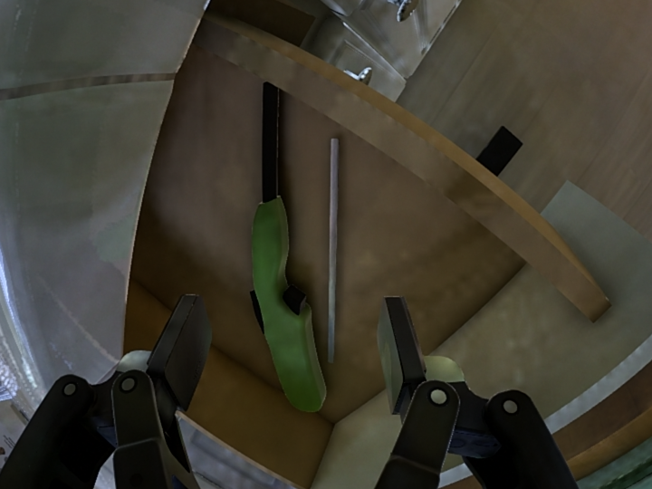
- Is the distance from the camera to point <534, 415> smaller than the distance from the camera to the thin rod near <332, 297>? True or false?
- True.
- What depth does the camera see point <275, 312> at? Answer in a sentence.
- That's 227 millimetres.
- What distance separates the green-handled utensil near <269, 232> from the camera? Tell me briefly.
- Looks like 202 millimetres.
